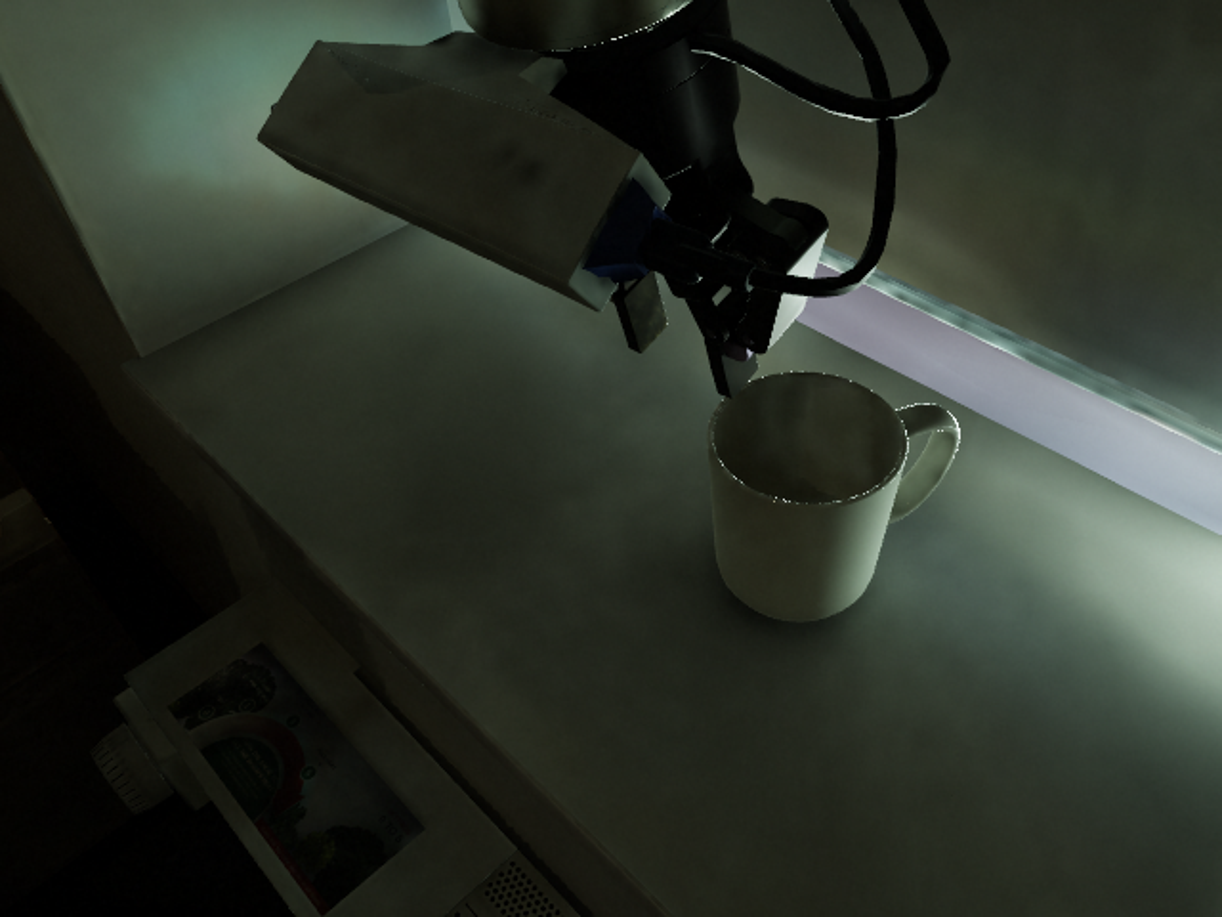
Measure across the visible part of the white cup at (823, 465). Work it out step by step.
True size ≈ 12.1 cm
Endpoints: (780, 618), (848, 380)
Size in the image = sqrt((848 - 780)^2 + (618 - 380)^2) = 248 px
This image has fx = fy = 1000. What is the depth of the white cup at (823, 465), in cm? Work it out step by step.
Depth = focal length * true size / size in the image = 1000 * 12.1 / 248 = 48.8 cm
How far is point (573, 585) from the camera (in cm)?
53.1
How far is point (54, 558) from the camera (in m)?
0.969
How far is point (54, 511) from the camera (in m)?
1.595
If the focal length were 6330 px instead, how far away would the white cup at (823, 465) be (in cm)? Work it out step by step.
Depth = focal length * true size / size in the image = 6330 * 12.1 / 248 = 308.8 cm
